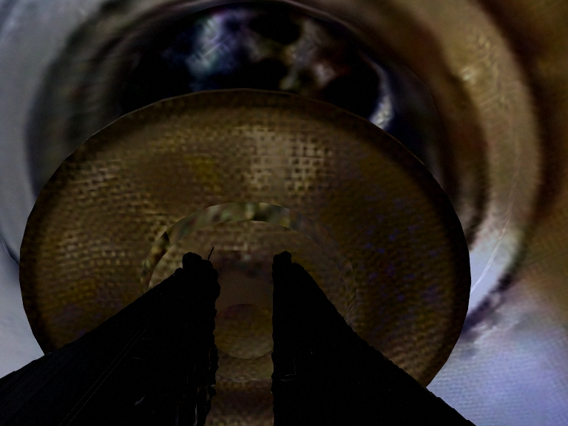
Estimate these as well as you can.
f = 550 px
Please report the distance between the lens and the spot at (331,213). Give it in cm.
9.5 cm or so.
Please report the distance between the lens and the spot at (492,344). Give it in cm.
13.2 cm or so.
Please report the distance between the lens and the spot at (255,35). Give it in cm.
12.2 cm or so.
